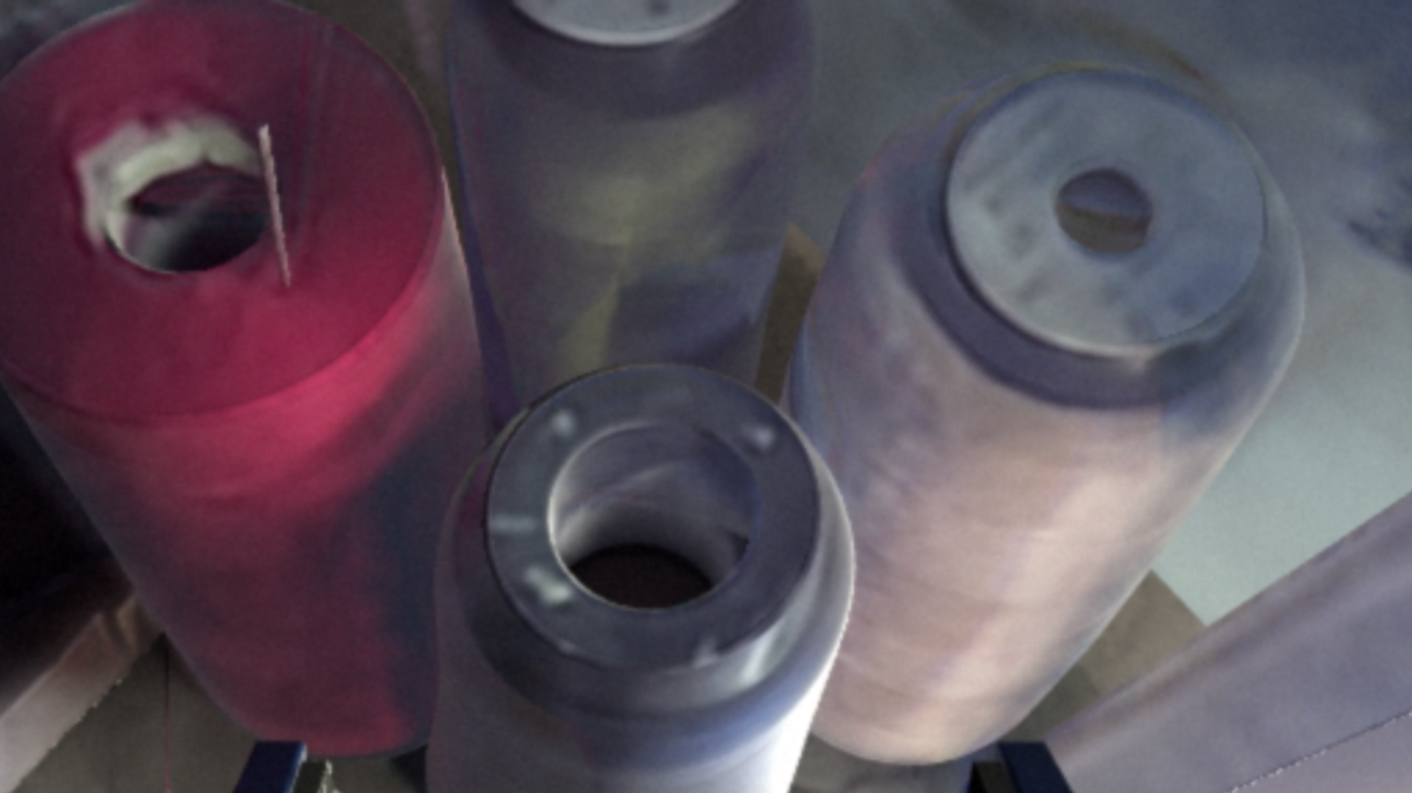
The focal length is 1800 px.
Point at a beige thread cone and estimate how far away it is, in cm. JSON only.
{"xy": [1084, 319], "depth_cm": 15.5}
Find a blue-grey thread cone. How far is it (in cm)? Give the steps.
Position in the image: (659, 752)
Edges: (433, 584), (811, 715)
Size in the image = √((811 − 433)² + (715 − 584)²) = 400 px
Real size ≈ 3.7 cm
Depth = focal length × real size ÷ size in the image = 1800 × 3.7 ÷ 400 = 16.6 cm
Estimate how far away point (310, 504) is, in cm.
16.8
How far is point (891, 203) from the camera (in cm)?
16.5
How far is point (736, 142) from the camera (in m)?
0.177
